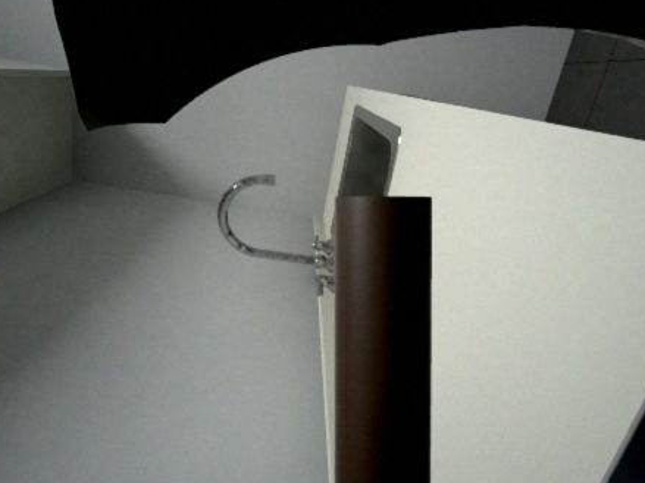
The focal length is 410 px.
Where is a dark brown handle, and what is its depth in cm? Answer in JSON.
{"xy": [388, 292], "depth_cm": 6.7}
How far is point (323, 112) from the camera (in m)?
1.508
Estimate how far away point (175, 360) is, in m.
0.728
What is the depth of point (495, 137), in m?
0.325
